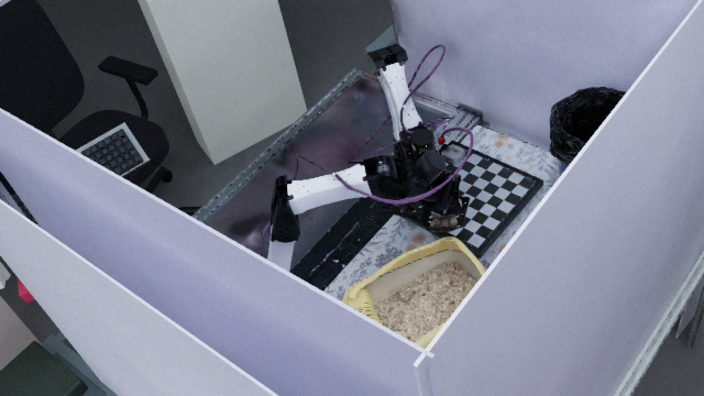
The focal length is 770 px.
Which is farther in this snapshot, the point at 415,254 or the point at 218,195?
the point at 218,195

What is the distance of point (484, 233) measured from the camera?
2.09 meters

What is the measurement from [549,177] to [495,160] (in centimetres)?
16.3

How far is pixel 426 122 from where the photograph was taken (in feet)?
8.07

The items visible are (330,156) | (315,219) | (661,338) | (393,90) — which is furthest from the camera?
(330,156)

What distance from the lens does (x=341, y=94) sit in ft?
8.63

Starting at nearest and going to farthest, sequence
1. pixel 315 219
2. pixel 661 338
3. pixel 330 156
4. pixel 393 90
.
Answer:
pixel 661 338 → pixel 393 90 → pixel 315 219 → pixel 330 156

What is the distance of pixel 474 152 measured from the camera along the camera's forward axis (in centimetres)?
230.0

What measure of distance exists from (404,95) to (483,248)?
45.9cm

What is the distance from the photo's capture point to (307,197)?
169.0 cm

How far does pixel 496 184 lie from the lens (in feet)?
7.22

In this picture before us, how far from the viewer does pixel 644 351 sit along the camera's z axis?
1.86m

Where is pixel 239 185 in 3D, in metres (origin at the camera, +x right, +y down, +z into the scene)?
(-0.352, -0.039, 2.410)

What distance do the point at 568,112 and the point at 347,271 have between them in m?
0.72

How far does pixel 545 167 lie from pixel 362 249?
23.11 inches

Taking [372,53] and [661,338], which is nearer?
[661,338]

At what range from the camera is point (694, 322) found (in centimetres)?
249.8

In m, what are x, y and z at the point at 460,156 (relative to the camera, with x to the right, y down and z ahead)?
(0.247, -0.094, 1.759)

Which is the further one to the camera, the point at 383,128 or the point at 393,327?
the point at 383,128

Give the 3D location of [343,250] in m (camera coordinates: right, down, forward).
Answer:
(-0.023, 0.146, 2.159)

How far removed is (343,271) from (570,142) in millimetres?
685

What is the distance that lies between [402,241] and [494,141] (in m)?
0.46

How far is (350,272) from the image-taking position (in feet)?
6.89
